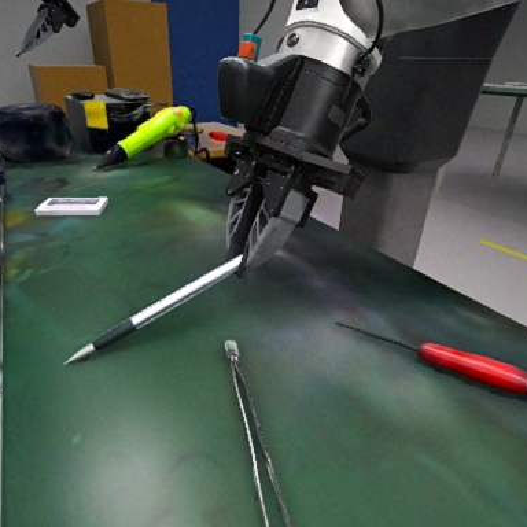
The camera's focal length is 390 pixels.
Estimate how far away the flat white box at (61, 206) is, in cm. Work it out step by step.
Real size ≈ 8.9 cm
Edge pixels: (38, 206), (105, 206)
Size in the image = 105 − 38 = 67 px
Distance = focal length × real size ÷ size in the image = 390 × 8.9 ÷ 67 = 51.8 cm
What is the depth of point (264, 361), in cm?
28.2
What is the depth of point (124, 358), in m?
0.283
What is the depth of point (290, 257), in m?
0.427
